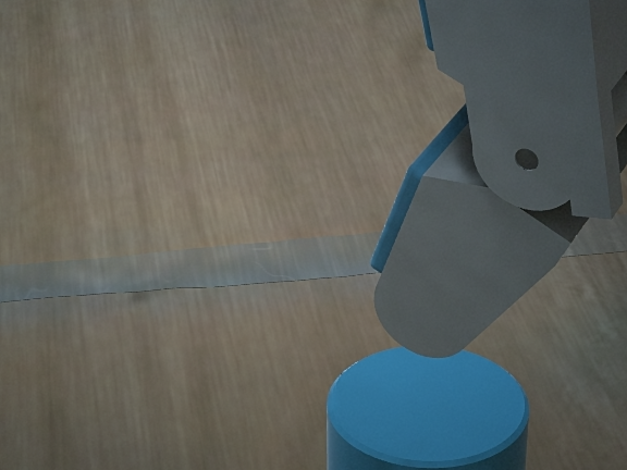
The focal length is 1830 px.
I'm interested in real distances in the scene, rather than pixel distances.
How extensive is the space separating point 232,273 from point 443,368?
11.9 centimetres

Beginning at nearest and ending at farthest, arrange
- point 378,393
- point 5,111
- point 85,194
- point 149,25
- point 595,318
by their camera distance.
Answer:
point 378,393 < point 595,318 < point 85,194 < point 5,111 < point 149,25

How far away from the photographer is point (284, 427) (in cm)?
44.8

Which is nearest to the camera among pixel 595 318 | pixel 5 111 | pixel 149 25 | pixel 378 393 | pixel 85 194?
pixel 378 393

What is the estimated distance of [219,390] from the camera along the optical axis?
18.15 inches

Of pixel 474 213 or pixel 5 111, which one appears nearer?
pixel 474 213

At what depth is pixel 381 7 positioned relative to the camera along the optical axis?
65.6 cm

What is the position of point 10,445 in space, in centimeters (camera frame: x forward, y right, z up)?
(44.2, -7.3, -5.1)

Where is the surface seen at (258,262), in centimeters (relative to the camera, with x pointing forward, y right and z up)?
(51.1, -1.5, -0.8)

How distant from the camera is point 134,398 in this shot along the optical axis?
0.458 metres

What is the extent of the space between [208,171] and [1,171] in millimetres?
63

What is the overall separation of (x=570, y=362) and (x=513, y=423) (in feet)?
0.294

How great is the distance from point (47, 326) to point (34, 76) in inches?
5.90

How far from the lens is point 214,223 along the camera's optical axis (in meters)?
0.530

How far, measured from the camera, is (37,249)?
1.701ft

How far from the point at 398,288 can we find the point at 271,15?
0.424 metres

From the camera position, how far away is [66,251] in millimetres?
517

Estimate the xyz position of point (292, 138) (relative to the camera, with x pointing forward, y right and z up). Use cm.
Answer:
(57.3, -0.7, 3.0)

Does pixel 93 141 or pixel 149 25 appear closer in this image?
pixel 93 141

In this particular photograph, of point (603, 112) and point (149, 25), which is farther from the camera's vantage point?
point (149, 25)

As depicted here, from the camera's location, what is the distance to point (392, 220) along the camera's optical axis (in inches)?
9.16

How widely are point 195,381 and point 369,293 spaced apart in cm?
6.0

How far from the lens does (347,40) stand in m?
0.633
